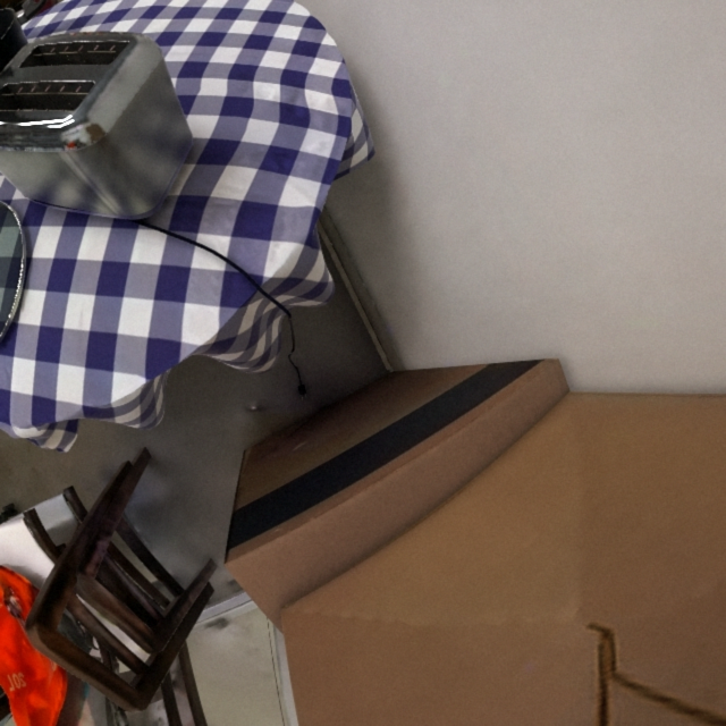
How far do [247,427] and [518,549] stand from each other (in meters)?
0.956

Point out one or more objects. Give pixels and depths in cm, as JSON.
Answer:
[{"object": "silver toaster", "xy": [125, 141], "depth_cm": 23.1}, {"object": "power cord", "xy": [247, 276], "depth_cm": 38.4}, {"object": "wooden chair", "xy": [95, 596], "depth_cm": 39.8}]

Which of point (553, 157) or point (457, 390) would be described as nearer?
point (553, 157)

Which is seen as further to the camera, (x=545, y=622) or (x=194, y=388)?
(x=194, y=388)

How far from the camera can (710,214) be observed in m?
0.206

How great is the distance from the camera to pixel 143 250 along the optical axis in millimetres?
356

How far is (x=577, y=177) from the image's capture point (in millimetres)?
331

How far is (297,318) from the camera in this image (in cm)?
114.6

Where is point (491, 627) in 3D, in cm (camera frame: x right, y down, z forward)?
(10.0, 20.5, 21.3)

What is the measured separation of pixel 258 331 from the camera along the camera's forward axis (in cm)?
50.3

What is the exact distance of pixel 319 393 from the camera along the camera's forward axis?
1.156 metres

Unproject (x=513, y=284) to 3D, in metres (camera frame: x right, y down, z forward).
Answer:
(0.240, -0.126, 0.530)

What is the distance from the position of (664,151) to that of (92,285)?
25.11 inches

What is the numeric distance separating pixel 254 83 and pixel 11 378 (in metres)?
0.523

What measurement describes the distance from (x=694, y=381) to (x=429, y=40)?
1.936 feet

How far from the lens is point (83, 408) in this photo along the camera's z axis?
33.0 centimetres

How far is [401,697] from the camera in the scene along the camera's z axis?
0.604ft

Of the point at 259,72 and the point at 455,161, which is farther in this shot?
the point at 455,161
